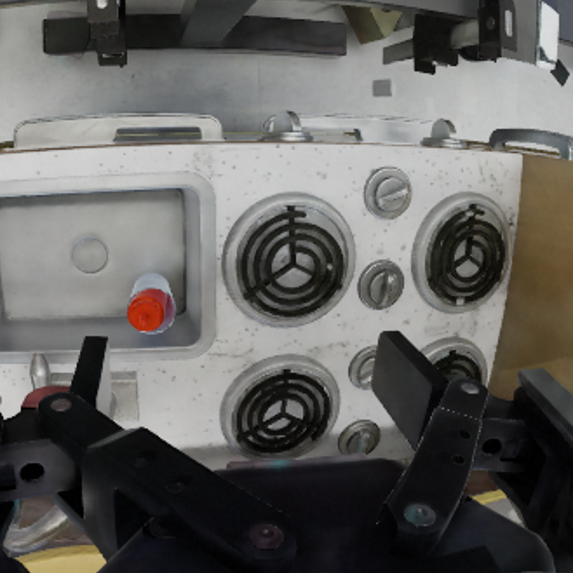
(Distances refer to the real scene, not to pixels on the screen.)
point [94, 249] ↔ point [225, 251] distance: 15 centimeters.
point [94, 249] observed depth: 51 centimeters.
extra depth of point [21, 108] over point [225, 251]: 38 centimeters.
